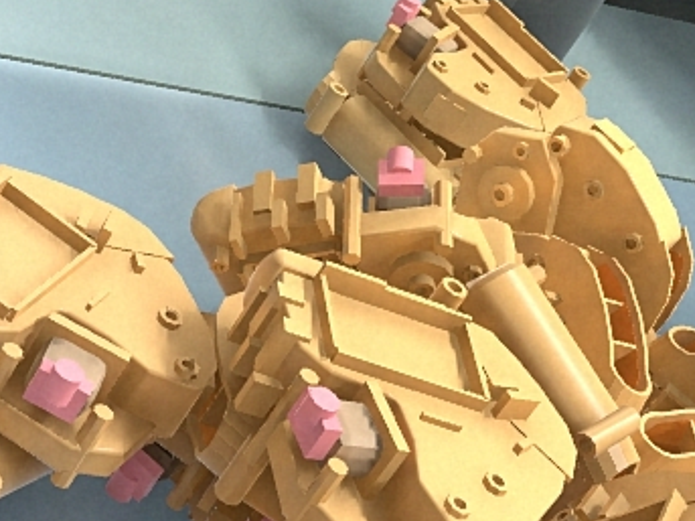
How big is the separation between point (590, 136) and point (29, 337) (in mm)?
201

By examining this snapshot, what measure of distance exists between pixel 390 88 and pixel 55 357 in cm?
25.4

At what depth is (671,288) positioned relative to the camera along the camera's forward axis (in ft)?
1.919

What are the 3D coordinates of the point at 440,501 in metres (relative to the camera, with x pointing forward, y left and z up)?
(0.411, -0.019, -0.050)

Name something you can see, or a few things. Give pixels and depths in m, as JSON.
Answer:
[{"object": "gearbox", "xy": [471, 469], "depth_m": 0.425}]

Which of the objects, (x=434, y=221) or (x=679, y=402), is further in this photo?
(x=679, y=402)

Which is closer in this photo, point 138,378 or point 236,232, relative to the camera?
point 138,378

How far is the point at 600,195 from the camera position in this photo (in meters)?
0.570

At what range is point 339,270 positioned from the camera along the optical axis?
446 millimetres

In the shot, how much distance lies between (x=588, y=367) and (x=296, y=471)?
104mm

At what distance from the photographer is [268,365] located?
1.416 feet

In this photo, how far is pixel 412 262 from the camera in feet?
1.662

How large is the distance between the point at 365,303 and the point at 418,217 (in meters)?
0.058

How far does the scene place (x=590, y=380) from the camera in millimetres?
488

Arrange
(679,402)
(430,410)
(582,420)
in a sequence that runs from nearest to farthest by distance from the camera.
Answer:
(430,410), (582,420), (679,402)

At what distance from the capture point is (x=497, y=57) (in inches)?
26.44

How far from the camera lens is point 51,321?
0.431 meters

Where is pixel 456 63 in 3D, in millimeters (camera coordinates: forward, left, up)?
(655, -37, 66)
